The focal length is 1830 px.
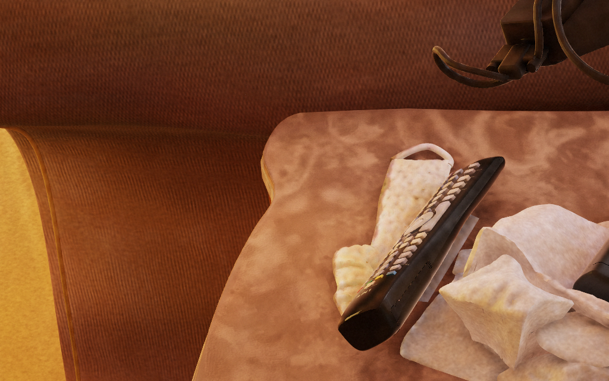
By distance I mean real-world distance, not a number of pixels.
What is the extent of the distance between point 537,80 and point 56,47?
0.373m

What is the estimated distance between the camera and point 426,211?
1.244 metres

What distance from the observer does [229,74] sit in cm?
141.8

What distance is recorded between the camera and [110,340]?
72.32 inches

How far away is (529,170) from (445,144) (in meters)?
0.071

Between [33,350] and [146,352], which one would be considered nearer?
[146,352]

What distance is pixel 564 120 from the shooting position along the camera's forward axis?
4.550 feet

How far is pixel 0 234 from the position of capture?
7.484 feet

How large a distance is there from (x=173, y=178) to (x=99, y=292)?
0.191m

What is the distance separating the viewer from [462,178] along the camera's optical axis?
4.151ft

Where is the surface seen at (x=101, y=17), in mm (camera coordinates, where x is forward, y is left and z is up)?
(1403, 156, 133)

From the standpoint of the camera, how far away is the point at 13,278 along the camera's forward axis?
7.243ft

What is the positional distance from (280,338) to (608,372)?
225 millimetres

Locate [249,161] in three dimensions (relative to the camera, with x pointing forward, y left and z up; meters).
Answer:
(1.625, 0.049, 0.026)

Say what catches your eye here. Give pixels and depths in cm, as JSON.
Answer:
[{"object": "black remote control", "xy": [434, 235], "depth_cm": 120.1}]

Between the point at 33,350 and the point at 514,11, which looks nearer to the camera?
the point at 514,11

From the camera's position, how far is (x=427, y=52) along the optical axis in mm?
1387

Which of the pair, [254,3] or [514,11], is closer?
[514,11]
